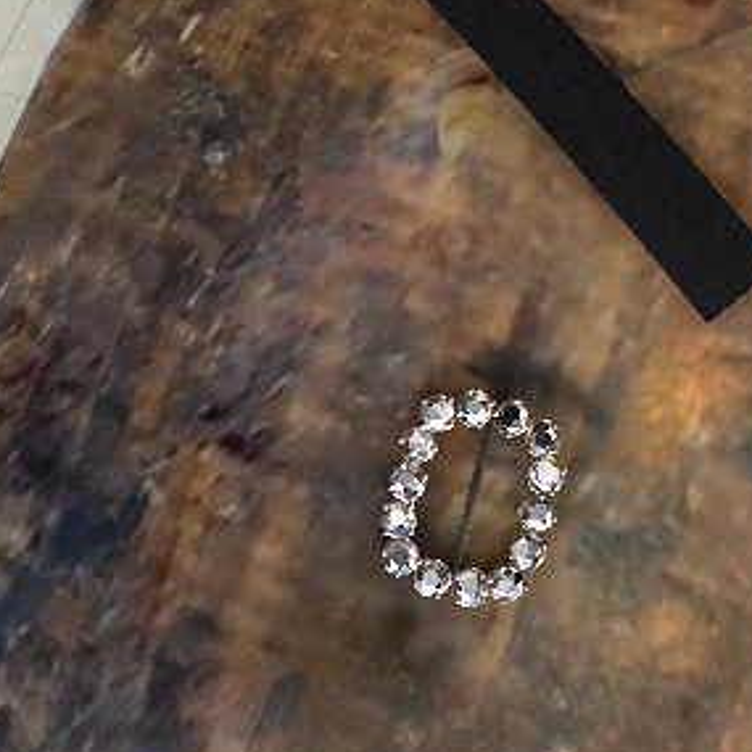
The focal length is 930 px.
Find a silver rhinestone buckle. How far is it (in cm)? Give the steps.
Location: (515, 412)
Edge pixels: (452, 593), (493, 401)
Size in pixels = √((493 − 452)² + (593 − 401)²) = 196 px
Real size ≈ 2.9 cm
Depth = focal length × real size ÷ size in pixels = 930 × 2.9 ÷ 196 = 13.8 cm
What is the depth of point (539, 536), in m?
0.135
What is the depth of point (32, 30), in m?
1.077
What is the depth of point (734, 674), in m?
0.134
